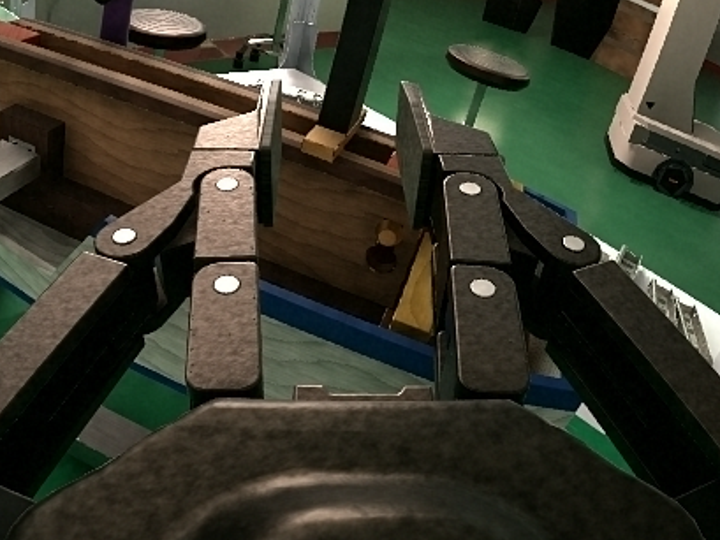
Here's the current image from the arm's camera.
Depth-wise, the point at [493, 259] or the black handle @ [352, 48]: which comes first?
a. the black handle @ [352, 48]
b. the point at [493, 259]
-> b
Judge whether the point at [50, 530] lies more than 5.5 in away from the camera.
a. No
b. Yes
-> a
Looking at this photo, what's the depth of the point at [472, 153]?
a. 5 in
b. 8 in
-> a
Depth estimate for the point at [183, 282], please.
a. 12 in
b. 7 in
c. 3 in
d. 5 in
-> d
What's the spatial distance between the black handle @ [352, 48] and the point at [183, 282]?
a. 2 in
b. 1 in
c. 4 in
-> c
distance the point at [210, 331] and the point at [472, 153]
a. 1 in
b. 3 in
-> b
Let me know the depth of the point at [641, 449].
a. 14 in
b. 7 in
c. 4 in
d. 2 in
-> c
